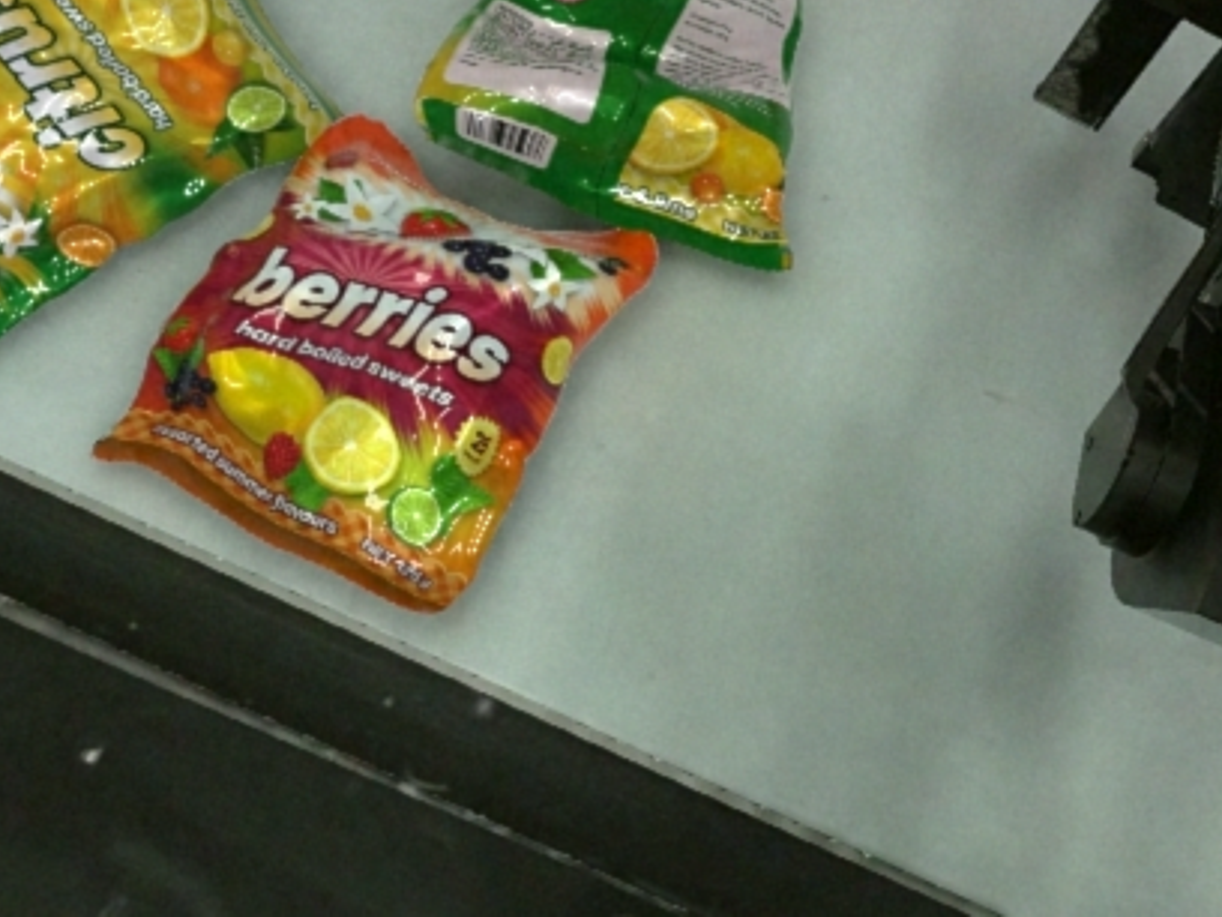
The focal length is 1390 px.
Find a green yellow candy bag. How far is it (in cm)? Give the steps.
Position in the image: (618, 115)
Opposite edges: (470, 6), (793, 104)
Apparent span = √((793 - 470)² + (104 - 6)²) = 338 px
Real span ≈ 12.3 cm
Distance from the camera = focal length · real span / apparent span = 1390 · 12.3 / 338 = 50.6 cm
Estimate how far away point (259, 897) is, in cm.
39.3
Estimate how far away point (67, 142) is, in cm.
45.5
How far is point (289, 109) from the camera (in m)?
0.486
